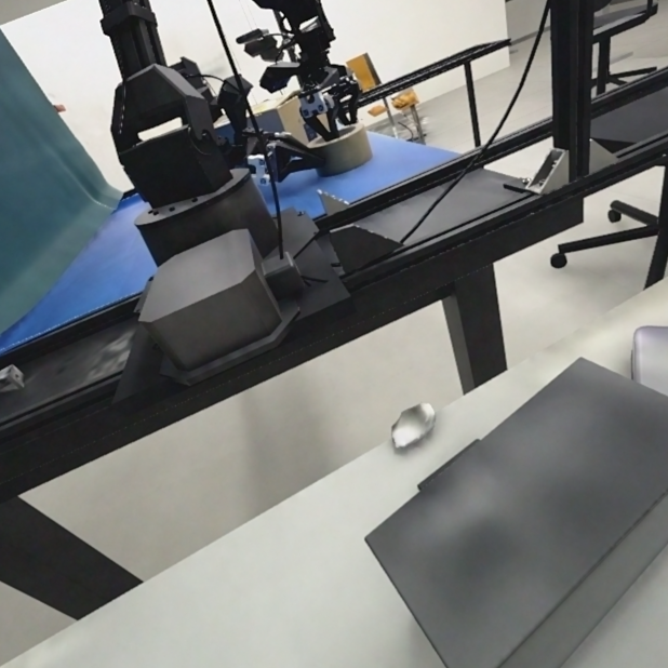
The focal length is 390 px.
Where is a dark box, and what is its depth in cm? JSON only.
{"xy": [497, 569], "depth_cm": 10.2}
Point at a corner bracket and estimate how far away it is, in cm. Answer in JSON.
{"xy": [13, 375], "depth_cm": 40.5}
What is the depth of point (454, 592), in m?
0.101
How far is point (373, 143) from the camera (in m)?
0.776
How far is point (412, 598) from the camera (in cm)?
10.3
